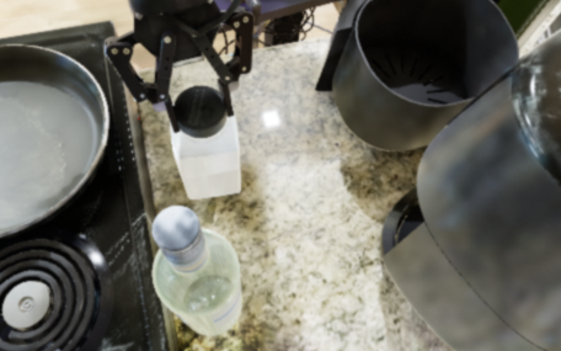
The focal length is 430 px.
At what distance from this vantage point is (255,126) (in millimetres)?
657

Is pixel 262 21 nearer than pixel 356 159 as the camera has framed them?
No

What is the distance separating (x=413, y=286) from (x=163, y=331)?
0.286 metres

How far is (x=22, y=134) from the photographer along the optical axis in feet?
1.809

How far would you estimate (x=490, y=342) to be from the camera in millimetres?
430

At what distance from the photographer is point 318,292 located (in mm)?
555

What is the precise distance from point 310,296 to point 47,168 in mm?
373

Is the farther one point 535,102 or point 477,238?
point 477,238

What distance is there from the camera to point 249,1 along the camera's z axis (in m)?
0.862

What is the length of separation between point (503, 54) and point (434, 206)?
31.2cm

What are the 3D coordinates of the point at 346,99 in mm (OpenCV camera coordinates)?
(94, -109, 614)

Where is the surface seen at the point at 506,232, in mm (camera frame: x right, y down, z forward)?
(176, 44, 338)

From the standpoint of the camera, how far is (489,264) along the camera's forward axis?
36.5cm

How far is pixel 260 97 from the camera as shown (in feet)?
2.231

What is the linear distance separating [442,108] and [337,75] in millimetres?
169

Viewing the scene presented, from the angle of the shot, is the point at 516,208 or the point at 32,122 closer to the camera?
the point at 516,208

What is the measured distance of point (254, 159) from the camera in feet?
2.074

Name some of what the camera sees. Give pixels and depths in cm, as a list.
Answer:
- clear bottle [198,275]: 32.4 cm
- sea salt jar [197,163]: 47.7 cm
